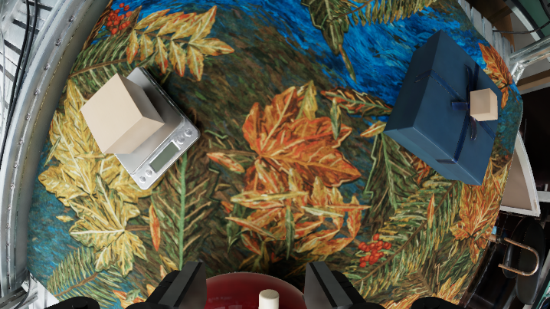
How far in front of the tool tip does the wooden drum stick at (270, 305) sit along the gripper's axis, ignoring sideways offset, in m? 0.065m.
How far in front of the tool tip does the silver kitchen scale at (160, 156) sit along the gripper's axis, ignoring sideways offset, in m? 0.183m.
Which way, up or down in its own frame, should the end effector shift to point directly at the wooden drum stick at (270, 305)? Down.
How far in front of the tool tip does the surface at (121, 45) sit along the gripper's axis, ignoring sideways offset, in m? 0.193m.
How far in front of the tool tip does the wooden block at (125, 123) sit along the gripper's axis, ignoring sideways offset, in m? 0.117m.
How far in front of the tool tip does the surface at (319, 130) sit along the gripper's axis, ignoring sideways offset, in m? 0.194m.
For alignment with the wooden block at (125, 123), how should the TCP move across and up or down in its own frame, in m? Left by 0.127m, up by 0.083m.
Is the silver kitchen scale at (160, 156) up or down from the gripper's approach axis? Up.
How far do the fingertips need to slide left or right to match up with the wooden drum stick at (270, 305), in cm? Right by 1.1cm.
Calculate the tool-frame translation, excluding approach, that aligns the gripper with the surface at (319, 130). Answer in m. Right by 0.078m, up by 0.083m.
